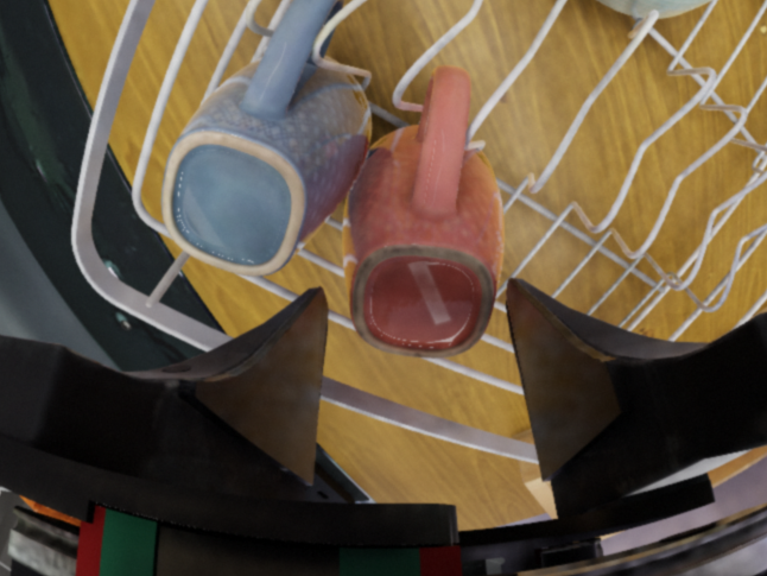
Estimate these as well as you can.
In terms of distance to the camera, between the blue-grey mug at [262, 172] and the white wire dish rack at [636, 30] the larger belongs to the white wire dish rack.
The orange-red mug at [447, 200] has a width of 0.057 meters.
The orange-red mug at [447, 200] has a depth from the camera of 0.132 meters.
